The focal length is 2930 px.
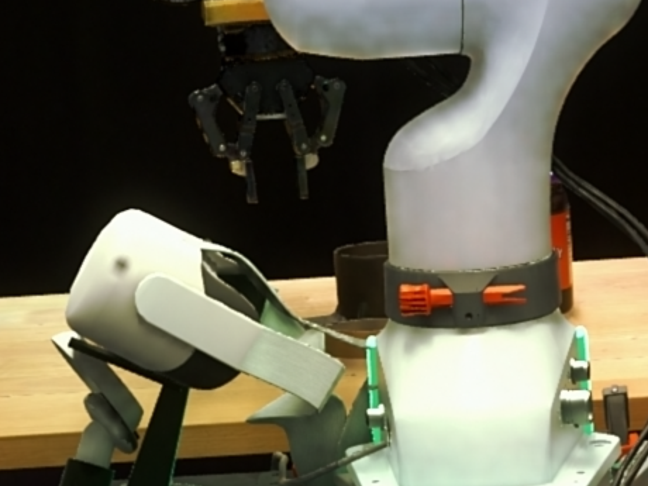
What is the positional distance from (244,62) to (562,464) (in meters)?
0.739

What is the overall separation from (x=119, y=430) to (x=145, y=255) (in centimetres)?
18.7

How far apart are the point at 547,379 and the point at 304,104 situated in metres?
1.233

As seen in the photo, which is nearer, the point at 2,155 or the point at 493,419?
the point at 493,419

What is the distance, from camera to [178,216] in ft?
10.301

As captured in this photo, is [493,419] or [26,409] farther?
[26,409]

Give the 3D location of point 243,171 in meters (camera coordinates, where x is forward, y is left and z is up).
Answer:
(2.561, 0.071, 0.063)

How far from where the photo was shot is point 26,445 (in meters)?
2.327

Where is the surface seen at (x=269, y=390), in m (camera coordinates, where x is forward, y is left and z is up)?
(2.423, 0.045, -0.122)

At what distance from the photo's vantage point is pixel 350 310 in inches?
104.11

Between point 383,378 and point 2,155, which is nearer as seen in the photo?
point 383,378

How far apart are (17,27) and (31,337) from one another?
529 mm

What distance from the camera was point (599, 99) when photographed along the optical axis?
3.133m

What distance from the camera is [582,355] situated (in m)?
1.988

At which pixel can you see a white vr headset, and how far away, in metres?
(203,335), 1.948 metres

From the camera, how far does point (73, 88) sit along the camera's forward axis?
3123mm

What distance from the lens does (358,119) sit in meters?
3.095

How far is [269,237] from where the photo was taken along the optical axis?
3.116 m
